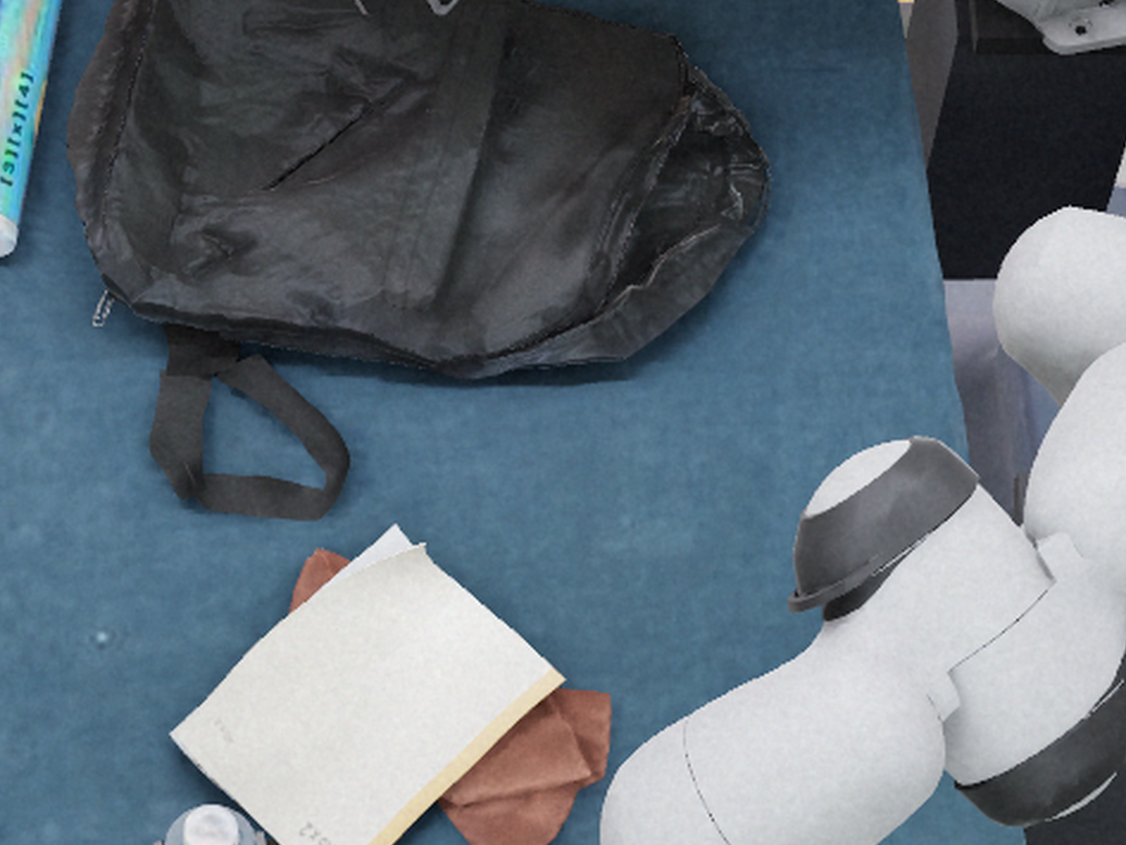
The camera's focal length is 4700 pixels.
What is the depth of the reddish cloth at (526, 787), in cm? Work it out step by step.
True span ≈ 13.1 cm
Endpoints: (468, 844), (611, 705)
Span in pixels = √((611 - 468)² + (844 - 705)²) = 199 px
Distance = focal length × true span / span in pixels = 4700 × 13.1 / 199 = 309.4 cm
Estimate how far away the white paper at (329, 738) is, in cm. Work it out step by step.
True span ≈ 20.0 cm
Endpoints: (250, 815), (476, 599)
Span in pixels = √((476 - 250)² + (815 - 599)²) = 313 px
Distance = focal length × true span / span in pixels = 4700 × 20.0 / 313 = 300.3 cm
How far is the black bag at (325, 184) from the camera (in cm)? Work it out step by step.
True span ≈ 40.7 cm
Endpoints: (112, 297), (632, 23)
Span in pixels = √((632 - 112)² + (297 - 23)²) = 588 px
Distance = focal length × true span / span in pixels = 4700 × 40.7 / 588 = 325.3 cm
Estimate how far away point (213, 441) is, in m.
3.068
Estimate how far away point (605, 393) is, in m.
3.092
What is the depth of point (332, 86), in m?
3.147
